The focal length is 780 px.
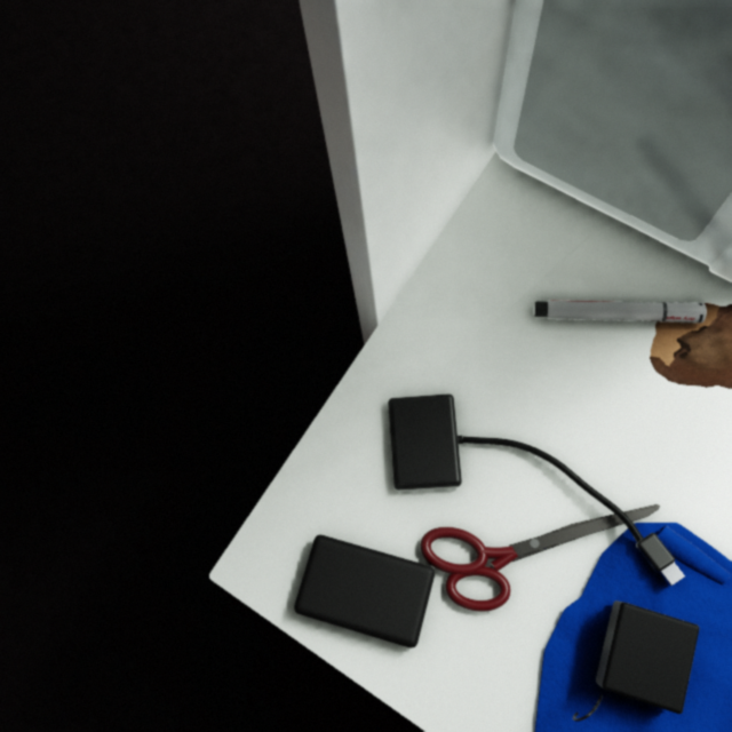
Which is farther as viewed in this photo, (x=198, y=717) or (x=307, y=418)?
(x=307, y=418)

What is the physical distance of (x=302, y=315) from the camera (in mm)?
1464

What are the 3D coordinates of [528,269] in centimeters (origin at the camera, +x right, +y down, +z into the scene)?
(13.7, -8.1, 65.2)

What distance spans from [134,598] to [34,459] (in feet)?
1.05

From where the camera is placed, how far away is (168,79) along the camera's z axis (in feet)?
5.42

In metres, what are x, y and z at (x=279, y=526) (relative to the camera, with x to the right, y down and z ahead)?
(-0.066, 0.124, 0.598)

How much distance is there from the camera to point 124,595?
132.4 cm

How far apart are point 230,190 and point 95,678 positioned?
36.51 inches

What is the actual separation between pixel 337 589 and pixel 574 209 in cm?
37.1

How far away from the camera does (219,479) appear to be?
137.6 cm

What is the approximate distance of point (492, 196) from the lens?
67.6cm

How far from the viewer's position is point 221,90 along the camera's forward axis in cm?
163.4

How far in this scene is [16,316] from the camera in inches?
59.06

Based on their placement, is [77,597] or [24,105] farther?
[24,105]

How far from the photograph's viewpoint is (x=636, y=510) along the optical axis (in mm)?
580

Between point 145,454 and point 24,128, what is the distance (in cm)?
77.0

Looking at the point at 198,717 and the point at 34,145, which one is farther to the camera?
the point at 34,145
